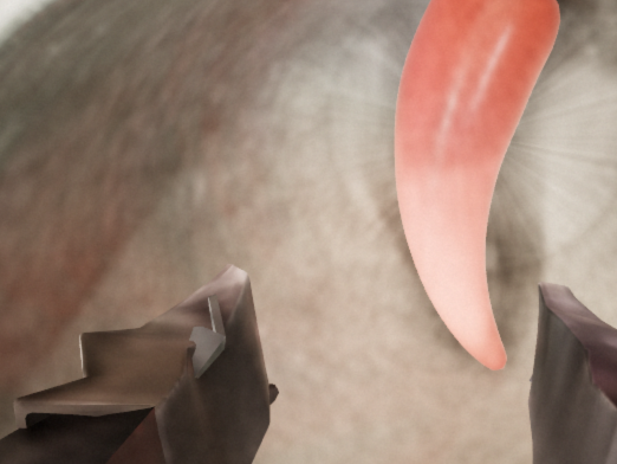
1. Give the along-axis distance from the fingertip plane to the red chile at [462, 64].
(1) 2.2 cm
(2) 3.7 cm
(2)
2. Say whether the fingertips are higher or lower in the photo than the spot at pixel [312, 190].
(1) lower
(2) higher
(1)
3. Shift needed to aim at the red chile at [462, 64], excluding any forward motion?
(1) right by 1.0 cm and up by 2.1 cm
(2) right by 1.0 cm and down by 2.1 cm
(1)
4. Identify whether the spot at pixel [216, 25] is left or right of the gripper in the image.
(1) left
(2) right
(1)
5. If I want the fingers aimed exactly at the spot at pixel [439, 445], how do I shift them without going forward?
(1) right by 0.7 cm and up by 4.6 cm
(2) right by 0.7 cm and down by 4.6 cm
(2)
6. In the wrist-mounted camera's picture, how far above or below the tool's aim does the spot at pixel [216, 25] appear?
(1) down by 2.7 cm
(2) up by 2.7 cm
(2)
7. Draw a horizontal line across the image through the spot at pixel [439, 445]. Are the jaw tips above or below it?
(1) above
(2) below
(1)
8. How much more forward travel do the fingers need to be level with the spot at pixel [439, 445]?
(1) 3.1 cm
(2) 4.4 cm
(1)
